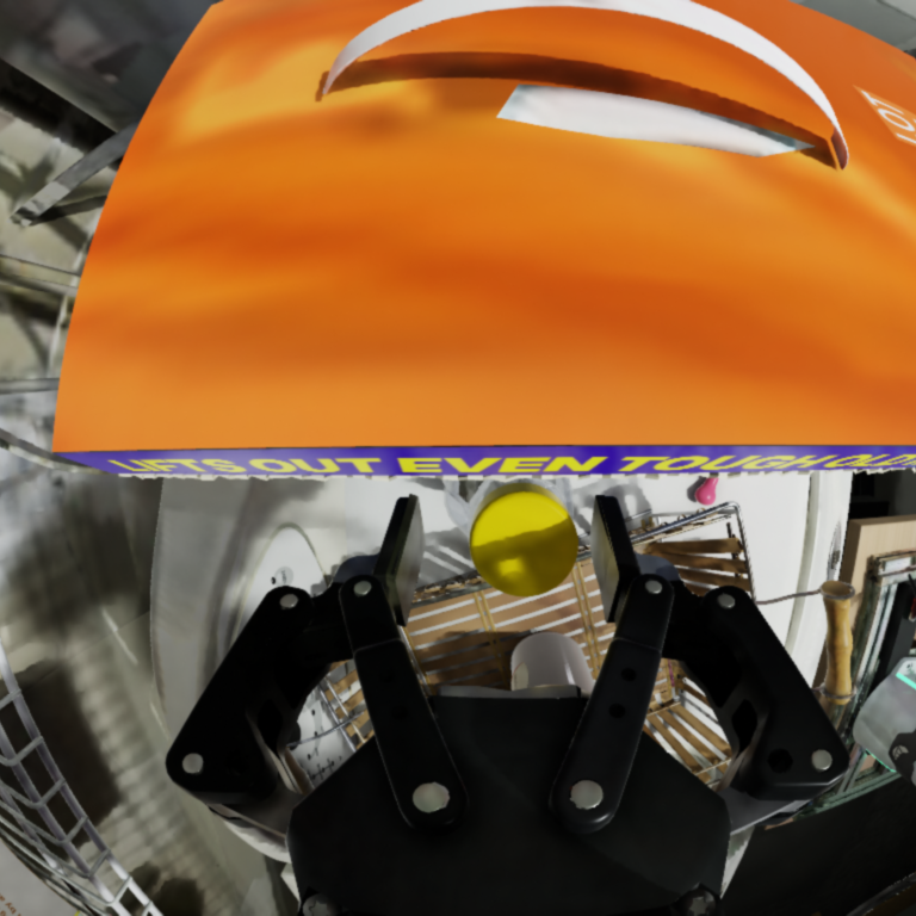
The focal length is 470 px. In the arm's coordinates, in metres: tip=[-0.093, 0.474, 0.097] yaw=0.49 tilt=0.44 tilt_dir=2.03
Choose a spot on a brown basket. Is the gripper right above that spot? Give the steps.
Brown basket: at (462, 592)
Going straight down, the gripper lands at: (503, 462)
Error right in the image ≈ -0.027 m
Error up in the image ≈ -0.082 m
Image right, in the arm's axes = (cos(yaw), sin(yaw)) = (cos(0.49), sin(0.49)) = (0.882, 0.471)
Image up, in the arm's axes = (-sin(yaw), cos(yaw)) = (-0.471, 0.882)
Move = error right × image right + error up × image up = -0.027 × (0.882, 0.471) + (-0.082) × (-0.471, 0.882) = (0.015, -0.085) m
Goal = tip + move = (-0.093, 0.474) + (0.015, -0.085) = (-0.078, 0.389) m
Distance to move = √(0.015² + (-0.085)²) = 0.086 m
Lined up (within 0.02 m)? 0.086 ≥ 0.02, so no
